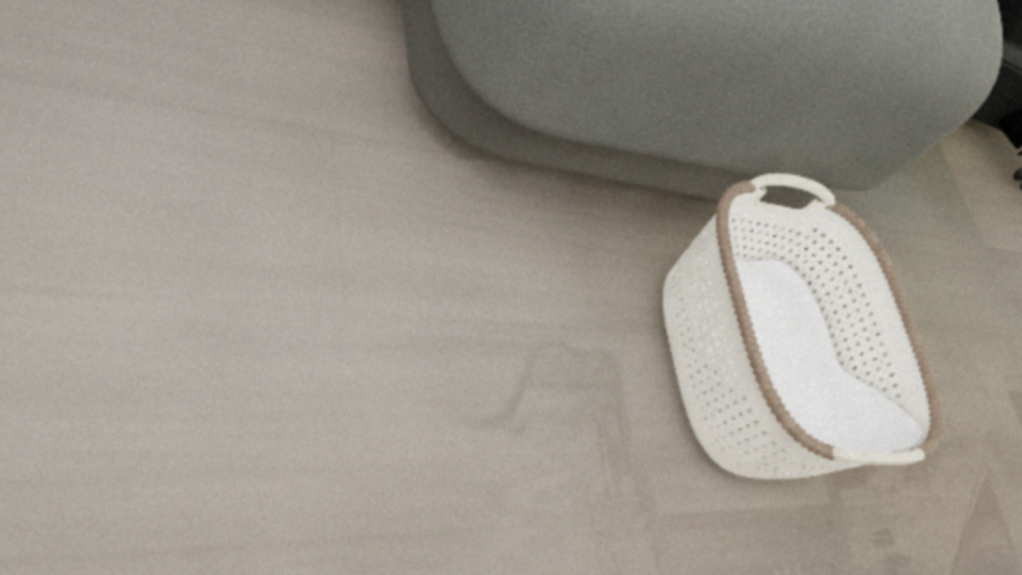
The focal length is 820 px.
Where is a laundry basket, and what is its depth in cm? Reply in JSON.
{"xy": [780, 413], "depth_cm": 70.9}
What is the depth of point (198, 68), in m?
0.751
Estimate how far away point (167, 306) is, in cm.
64.0
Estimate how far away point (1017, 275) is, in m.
1.309
